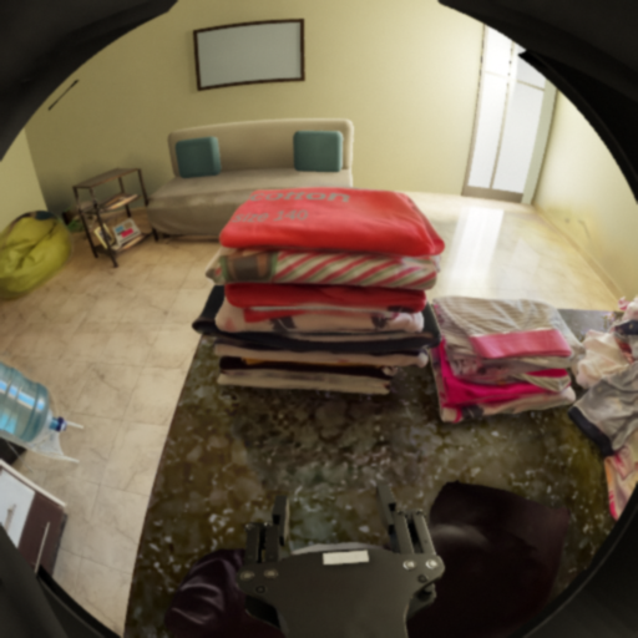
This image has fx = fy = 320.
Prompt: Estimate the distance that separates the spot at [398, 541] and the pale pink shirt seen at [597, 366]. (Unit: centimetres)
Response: 48.8cm

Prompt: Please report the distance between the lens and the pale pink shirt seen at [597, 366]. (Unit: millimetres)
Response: 386mm

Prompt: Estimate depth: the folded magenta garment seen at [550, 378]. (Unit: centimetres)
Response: 36.6cm

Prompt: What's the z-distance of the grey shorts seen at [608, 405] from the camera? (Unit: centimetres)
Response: 34.6cm

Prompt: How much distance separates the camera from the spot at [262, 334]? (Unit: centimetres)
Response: 33.6cm

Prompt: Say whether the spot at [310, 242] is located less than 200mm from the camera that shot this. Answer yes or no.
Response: no

